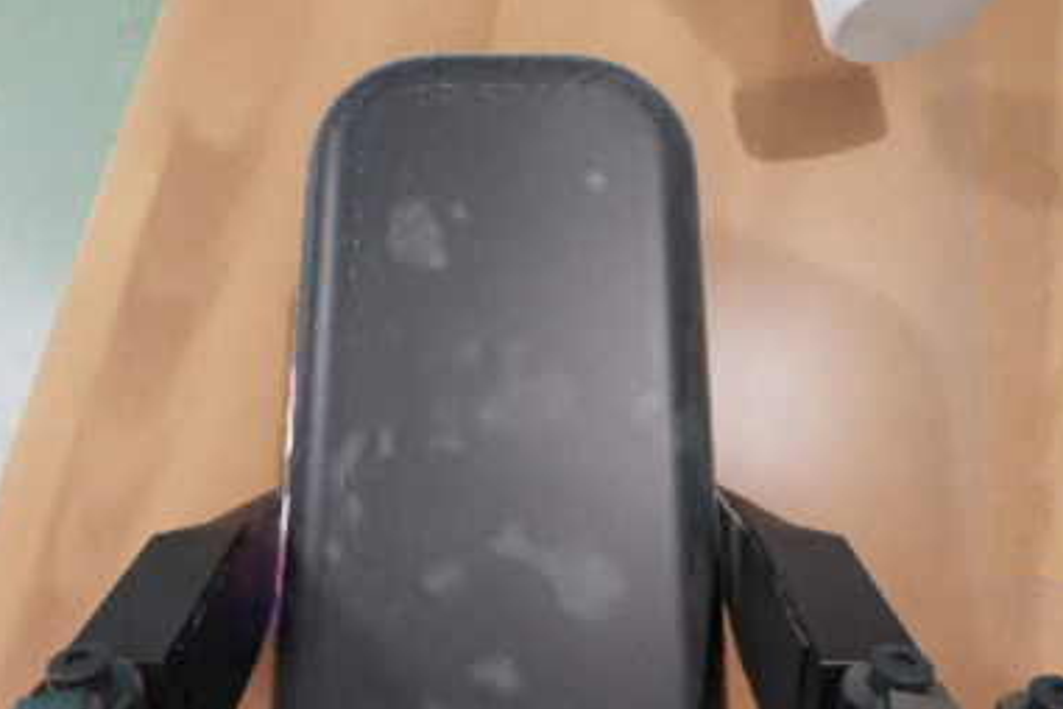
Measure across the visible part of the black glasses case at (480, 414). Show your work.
Physical span ≈ 6.0 cm
Opposite edges: (288, 414), (711, 414)
Span in the image = 711 - 288 = 423 px
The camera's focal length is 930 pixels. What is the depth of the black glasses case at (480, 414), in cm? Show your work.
Depth = focal length × physical span / span in the image = 930 × 6.0 / 423 = 13.2 cm
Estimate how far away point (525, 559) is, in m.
0.124
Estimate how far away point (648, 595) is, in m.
0.123
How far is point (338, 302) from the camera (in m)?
0.134
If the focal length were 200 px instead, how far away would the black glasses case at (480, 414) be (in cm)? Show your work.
Depth = focal length × physical span / span in the image = 200 × 6.0 / 423 = 2.8 cm
